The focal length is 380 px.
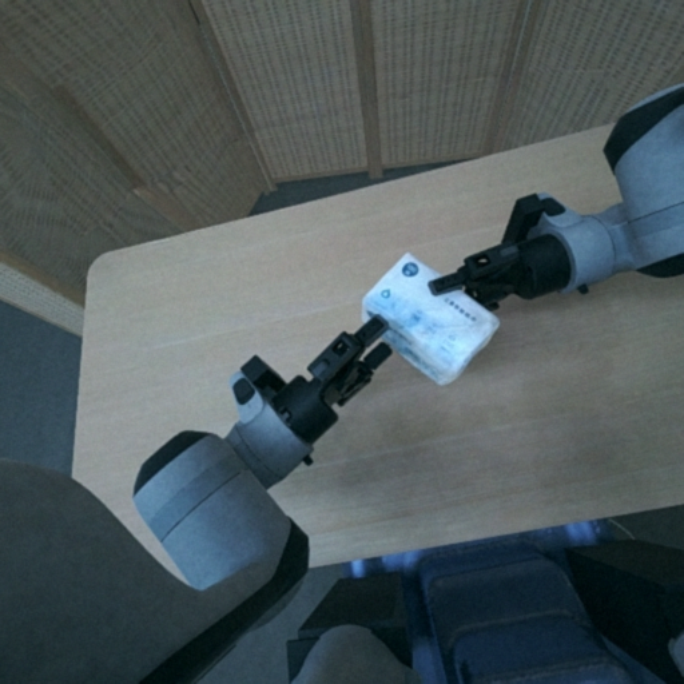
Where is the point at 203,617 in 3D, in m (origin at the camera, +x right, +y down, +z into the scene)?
(-0.073, 0.145, 0.201)

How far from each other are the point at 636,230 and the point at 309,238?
554 mm

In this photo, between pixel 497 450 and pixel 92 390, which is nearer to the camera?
pixel 497 450

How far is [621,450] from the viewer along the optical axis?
564mm

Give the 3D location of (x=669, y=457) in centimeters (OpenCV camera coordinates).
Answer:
(47.5, 16.7, 55.1)

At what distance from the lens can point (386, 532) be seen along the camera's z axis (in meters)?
0.575

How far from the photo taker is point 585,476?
1.835 feet

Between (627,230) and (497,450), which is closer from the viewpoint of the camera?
(627,230)

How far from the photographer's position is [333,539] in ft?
1.916

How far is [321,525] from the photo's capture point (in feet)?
1.947

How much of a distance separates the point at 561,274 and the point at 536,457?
286 millimetres

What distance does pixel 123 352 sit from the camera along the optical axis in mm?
769

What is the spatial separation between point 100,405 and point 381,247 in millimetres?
626

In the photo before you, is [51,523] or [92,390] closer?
[51,523]

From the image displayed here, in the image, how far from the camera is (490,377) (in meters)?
0.633

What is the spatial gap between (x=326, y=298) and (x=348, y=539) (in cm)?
41.7

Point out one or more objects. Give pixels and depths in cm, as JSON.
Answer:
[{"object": "white tissue packet", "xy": [460, 327], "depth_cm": 43.9}]

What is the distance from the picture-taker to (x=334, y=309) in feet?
2.382
